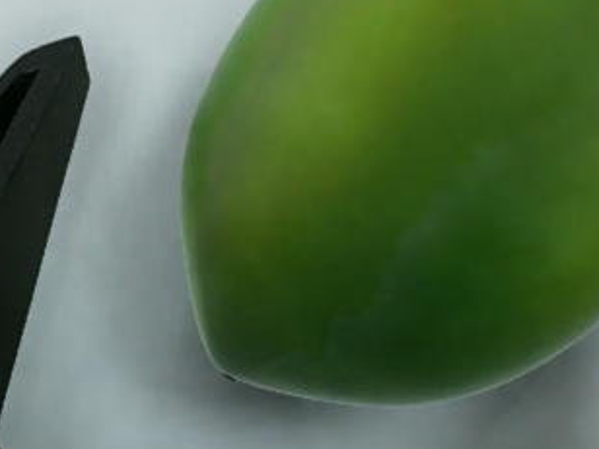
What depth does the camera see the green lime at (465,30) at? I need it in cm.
~8.0 centimeters.
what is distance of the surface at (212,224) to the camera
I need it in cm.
~9.5 centimeters.
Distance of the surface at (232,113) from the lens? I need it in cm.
~9.4 centimeters.
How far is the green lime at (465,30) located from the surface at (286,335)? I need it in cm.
~3.9 centimeters.
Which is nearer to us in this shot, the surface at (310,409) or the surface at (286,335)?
The surface at (286,335).
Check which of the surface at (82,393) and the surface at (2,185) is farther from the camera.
The surface at (82,393).
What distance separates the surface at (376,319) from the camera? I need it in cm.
~8.7 centimeters.
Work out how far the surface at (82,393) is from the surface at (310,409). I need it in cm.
~4.0 centimeters.
